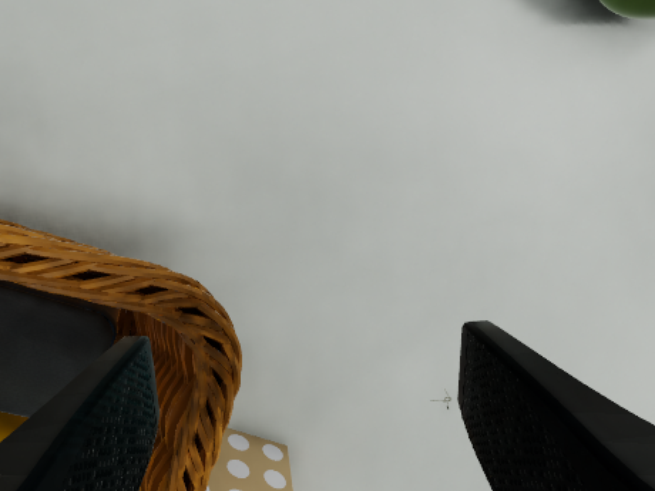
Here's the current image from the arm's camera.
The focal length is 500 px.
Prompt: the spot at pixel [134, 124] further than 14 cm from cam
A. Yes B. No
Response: A. Yes

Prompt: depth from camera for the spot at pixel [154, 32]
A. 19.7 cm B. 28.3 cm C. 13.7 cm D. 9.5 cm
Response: A. 19.7 cm

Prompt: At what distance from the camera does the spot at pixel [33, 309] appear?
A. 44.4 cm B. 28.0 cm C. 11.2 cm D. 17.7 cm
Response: D. 17.7 cm

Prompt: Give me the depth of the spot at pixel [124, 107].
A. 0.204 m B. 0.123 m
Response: A. 0.204 m

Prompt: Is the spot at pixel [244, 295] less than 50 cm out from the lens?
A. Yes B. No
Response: A. Yes

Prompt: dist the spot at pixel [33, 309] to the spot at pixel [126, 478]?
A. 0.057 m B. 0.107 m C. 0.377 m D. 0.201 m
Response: B. 0.107 m

